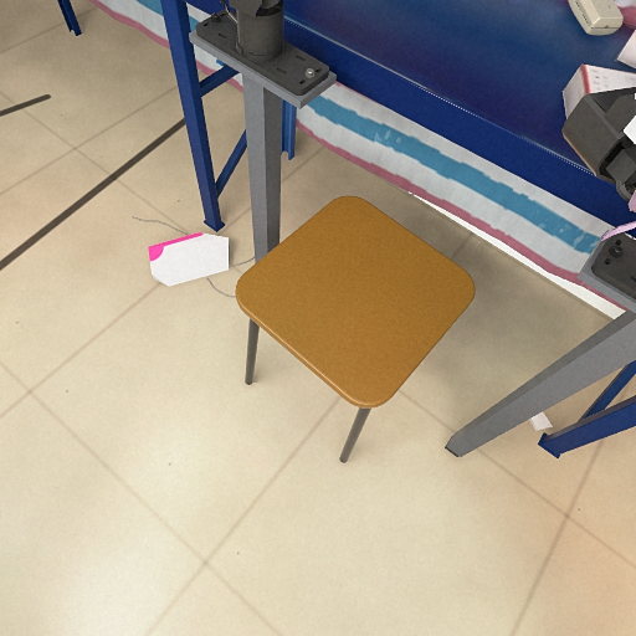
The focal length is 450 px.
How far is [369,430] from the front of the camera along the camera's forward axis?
3.758ft

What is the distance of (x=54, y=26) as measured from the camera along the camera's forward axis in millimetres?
1808

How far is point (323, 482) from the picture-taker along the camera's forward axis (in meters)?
1.08

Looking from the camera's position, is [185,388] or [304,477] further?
[185,388]

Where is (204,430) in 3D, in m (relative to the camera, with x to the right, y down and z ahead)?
(-0.279, 0.276, 1.112)

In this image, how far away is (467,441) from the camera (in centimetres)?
103.1

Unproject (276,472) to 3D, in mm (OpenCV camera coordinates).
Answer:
(-99, 368, 1079)

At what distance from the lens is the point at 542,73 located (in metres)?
0.71

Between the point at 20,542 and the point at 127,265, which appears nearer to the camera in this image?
the point at 20,542

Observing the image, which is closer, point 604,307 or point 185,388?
point 185,388

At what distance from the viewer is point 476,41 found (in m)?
0.73

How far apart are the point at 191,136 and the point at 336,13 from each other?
1.647 ft

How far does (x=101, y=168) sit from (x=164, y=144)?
0.22m

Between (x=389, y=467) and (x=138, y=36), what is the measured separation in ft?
6.18

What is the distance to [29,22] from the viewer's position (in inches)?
71.09

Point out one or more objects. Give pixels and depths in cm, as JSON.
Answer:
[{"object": "stool", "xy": [319, 278], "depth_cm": 82.2}, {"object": "carton", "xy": [184, 263], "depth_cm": 129.8}]

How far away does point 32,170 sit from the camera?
1452 millimetres

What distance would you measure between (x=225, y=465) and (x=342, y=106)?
1.02 metres
